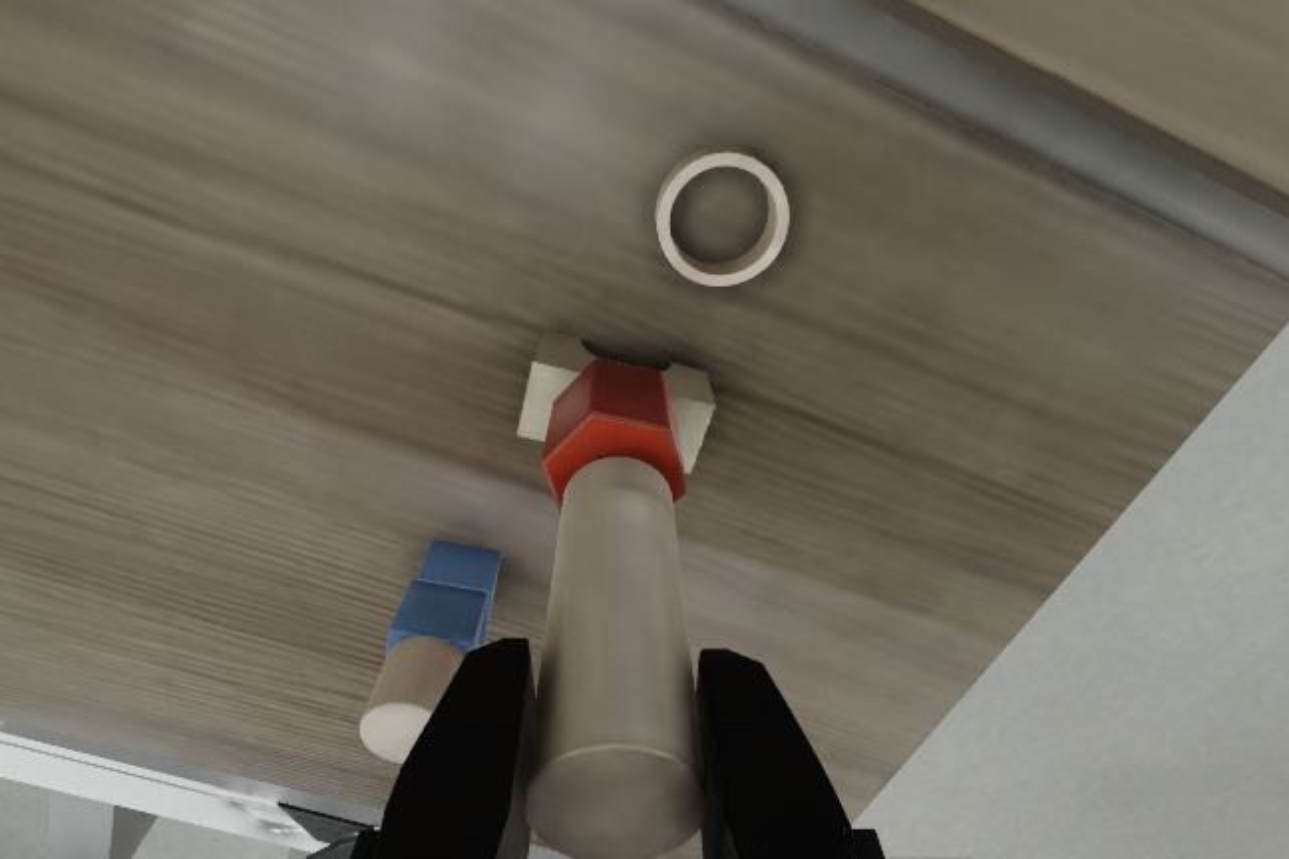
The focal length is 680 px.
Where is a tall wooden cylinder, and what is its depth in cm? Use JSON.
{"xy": [597, 794], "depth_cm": 10.5}
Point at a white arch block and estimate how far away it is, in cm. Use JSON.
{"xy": [542, 390], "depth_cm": 22.1}
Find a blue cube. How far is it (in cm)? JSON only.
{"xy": [456, 571], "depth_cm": 27.0}
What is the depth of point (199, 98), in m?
0.207
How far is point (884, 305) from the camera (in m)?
0.237
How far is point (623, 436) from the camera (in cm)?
18.5
